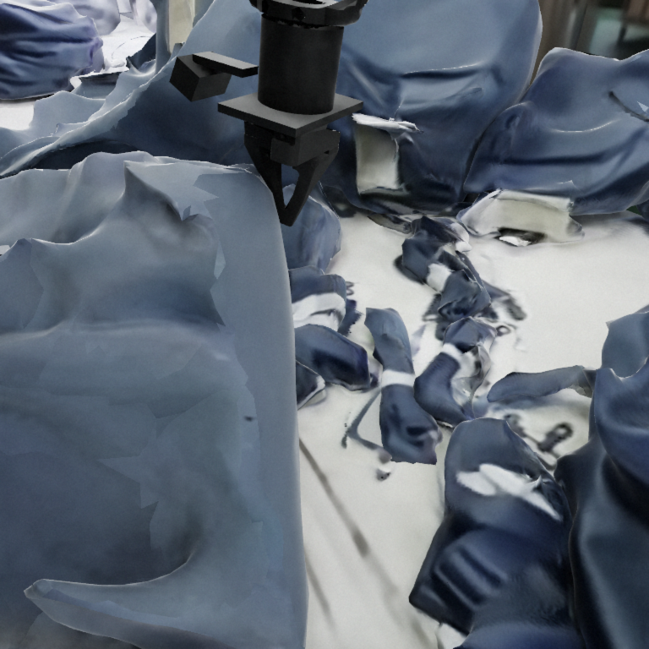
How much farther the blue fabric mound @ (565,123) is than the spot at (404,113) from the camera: 0.125 metres.
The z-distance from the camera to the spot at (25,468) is 0.328 metres.
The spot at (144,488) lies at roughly 0.350 metres from the camera.
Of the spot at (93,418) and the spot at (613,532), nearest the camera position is the spot at (93,418).
